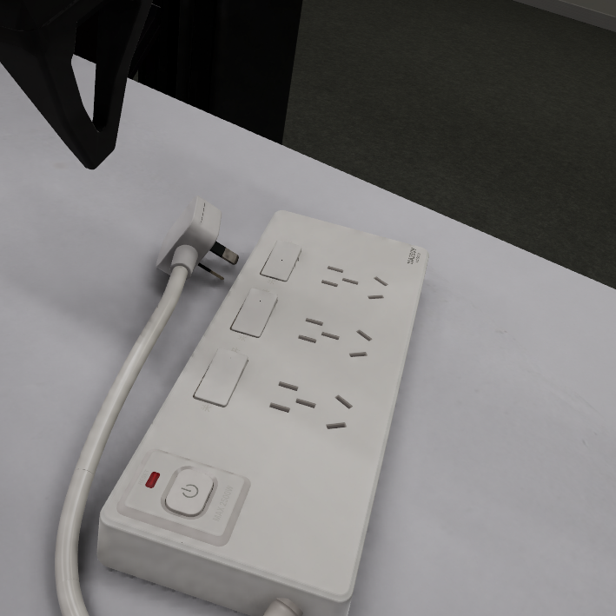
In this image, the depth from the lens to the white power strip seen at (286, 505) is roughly 26 cm.
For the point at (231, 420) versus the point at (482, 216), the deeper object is the point at (482, 216).
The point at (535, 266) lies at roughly 45 cm from the camera.
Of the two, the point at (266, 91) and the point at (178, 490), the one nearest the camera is the point at (178, 490).
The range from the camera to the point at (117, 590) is 25 cm.
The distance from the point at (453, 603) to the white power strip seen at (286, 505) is 7 cm.
